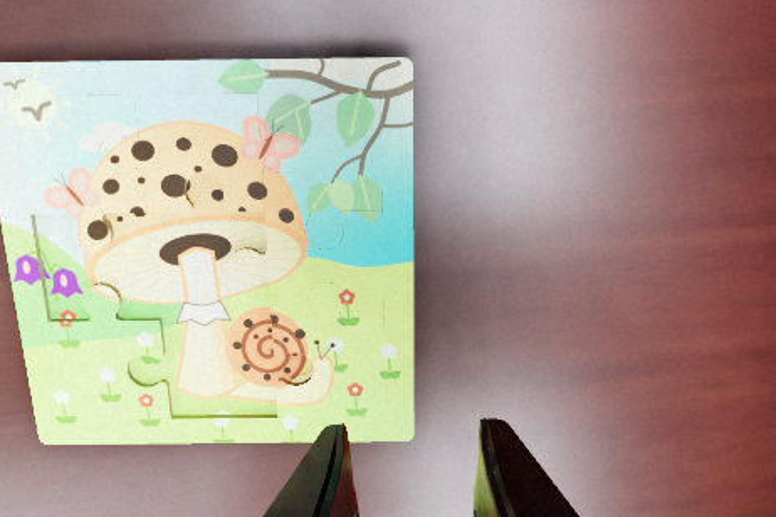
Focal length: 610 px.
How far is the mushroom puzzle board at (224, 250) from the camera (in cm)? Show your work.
Real size: about 14.4 cm
Edge pixels: (6, 254), (412, 248)
Size in pixels = sqrt((412 - 6)^2 + (254 - 248)^2) = 406 px
Distance = focal length * real size / size in pixels = 610 * 14.4 / 406 = 21.6 cm
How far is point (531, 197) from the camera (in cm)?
21.7
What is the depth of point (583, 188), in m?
0.216
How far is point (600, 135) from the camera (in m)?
0.211
